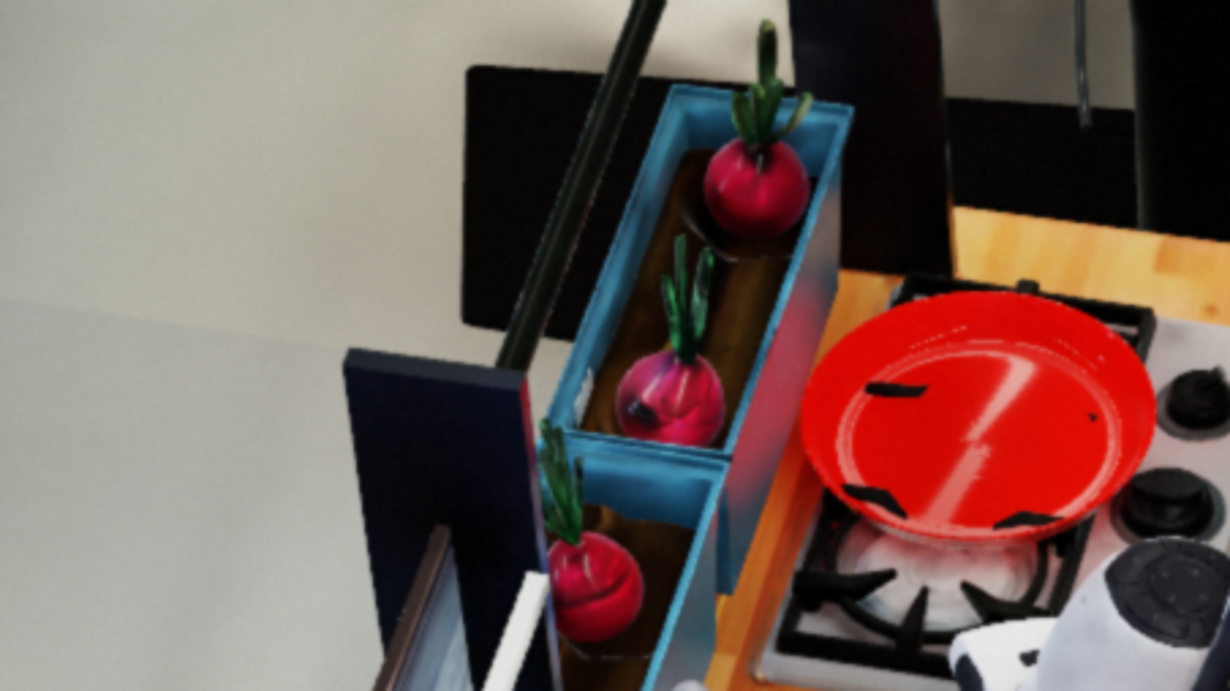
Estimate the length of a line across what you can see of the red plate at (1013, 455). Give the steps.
Actual span ~ 18.3 cm
Opposite edges: (800, 420), (1155, 420)
Span in the image = 1155 - 800 = 355 px
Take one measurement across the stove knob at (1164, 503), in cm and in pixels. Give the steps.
Actual span ~ 5.0 cm
Opposite edges: (1118, 503), (1215, 503)
Span in the image = 1215 - 1118 = 97 px
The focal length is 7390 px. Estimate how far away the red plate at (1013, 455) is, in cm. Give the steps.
Depth = focal length * actual span / span in the image = 7390 * 18.3 / 355 = 380.9 cm
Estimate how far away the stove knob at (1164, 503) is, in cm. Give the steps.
Depth = focal length * actual span / span in the image = 7390 * 5.0 / 97 = 380.9 cm
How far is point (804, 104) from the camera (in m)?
3.724
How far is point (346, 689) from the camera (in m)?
4.553
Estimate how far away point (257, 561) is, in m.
4.636
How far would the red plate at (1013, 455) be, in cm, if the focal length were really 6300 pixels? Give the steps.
Depth = focal length * actual span / span in the image = 6300 * 18.3 / 355 = 324.8 cm
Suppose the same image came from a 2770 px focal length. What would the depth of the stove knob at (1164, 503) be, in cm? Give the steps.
Depth = focal length * actual span / span in the image = 2770 * 5.0 / 97 = 142.8 cm
